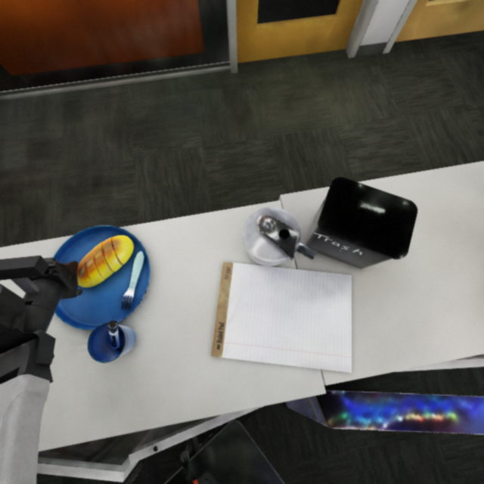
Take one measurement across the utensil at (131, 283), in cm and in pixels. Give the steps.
Physical size ≈ 14.1 cm
Opposite edges: (124, 310), (141, 251)
Apparent size = √((141 - 124)² + (310 - 251)²) = 61 px
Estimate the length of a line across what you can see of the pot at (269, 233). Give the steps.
Physical size ≈ 12.6 cm
Opposite edges: (256, 211), (286, 259)
Apparent size = √((286 - 256)² + (259 - 211)²) = 57 px
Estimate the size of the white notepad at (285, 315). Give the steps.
Physical size ≈ 31.1 cm
Opposite edges: (216, 308), (351, 323)
Apparent size = √((351 - 216)² + (323 - 308)²) = 136 px
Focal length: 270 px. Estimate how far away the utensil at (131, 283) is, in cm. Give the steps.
Depth = focal length × physical size / apparent size = 270 × 14.1 / 61 = 62.4 cm
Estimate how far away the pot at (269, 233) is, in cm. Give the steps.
Depth = focal length × physical size / apparent size = 270 × 12.6 / 57 = 59.7 cm
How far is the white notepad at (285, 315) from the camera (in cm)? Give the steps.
Depth = focal length × physical size / apparent size = 270 × 31.1 / 136 = 61.7 cm
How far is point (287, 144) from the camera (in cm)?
198.2
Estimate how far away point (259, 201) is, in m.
1.859
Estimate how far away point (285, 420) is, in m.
1.497
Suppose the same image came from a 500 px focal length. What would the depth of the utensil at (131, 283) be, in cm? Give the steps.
Depth = focal length × physical size / apparent size = 500 × 14.1 / 61 = 115.6 cm
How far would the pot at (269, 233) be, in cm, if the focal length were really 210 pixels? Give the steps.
Depth = focal length × physical size / apparent size = 210 × 12.6 / 57 = 46.4 cm
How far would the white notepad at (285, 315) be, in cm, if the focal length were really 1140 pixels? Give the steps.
Depth = focal length × physical size / apparent size = 1140 × 31.1 / 136 = 260.7 cm
